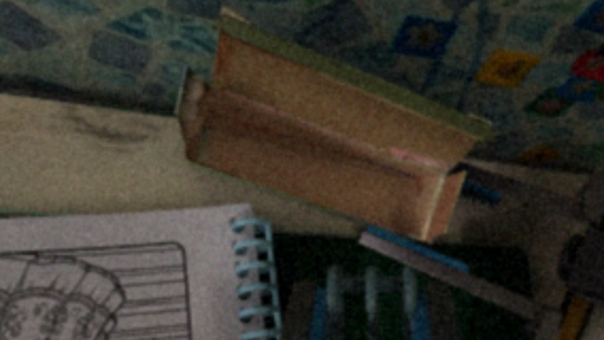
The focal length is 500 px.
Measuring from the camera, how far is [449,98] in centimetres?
23.9

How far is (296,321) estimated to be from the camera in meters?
0.11

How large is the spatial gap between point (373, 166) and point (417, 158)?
46 millimetres

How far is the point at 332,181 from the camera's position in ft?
0.79

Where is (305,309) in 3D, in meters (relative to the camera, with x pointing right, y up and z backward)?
(0.002, -0.032, -0.113)

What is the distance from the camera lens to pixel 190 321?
0.20m

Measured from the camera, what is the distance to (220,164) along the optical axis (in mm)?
236

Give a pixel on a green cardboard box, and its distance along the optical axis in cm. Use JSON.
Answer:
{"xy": [403, 190], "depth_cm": 24.4}

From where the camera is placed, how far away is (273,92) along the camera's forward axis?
18.3cm

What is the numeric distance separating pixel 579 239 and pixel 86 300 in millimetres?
180

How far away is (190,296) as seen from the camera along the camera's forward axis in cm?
20.4

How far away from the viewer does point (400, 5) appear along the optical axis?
0.19m

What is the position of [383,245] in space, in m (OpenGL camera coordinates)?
(0.036, -0.033, -0.207)

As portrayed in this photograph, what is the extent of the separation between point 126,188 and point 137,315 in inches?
2.22
